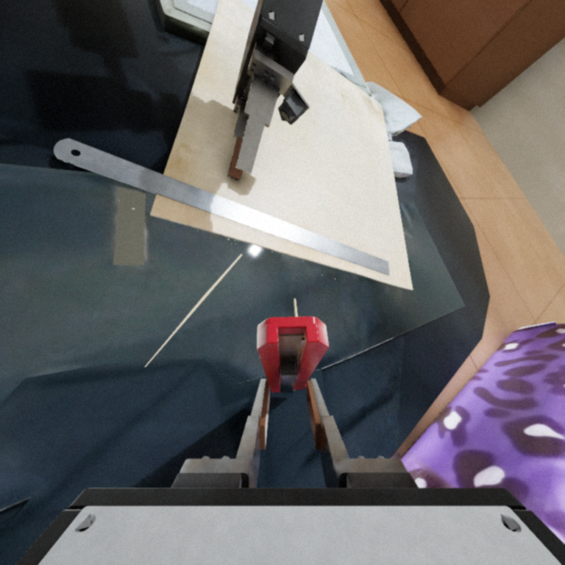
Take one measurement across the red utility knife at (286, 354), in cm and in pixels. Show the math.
Actual size ≈ 2.8 cm
Edges: (259, 355), (325, 353)
Size in the image = √((325 − 259)² + (355 − 353)²) = 66 px
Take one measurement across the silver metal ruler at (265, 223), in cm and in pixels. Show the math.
Actual size ≈ 43.6 cm
Edges: (55, 145), (389, 270)
Size in the image = √((389 − 55)² + (270 − 145)²) = 357 px
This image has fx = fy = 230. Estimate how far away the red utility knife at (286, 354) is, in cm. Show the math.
Depth = focal length × actual size / size in the image = 230 × 2.8 / 66 = 9.8 cm
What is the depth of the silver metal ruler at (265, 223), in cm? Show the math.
Depth = focal length × actual size / size in the image = 230 × 43.6 / 357 = 28.1 cm
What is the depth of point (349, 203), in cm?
39.0
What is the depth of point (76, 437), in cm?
15.4
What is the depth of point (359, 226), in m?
0.385
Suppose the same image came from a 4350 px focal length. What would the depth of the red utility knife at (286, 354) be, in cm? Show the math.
Depth = focal length × actual size / size in the image = 4350 × 2.8 / 66 = 184.5 cm
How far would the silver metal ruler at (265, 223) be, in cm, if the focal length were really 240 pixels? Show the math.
Depth = focal length × actual size / size in the image = 240 × 43.6 / 357 = 29.3 cm
